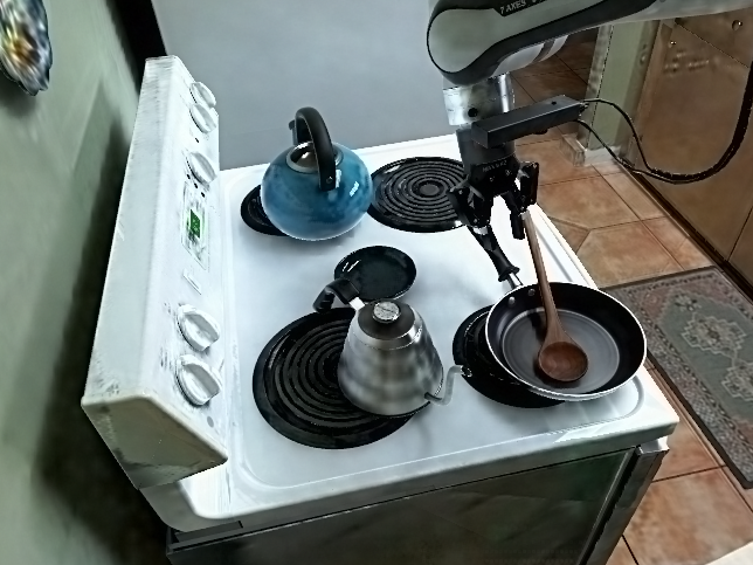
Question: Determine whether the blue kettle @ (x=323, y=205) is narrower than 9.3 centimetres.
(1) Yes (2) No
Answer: 2

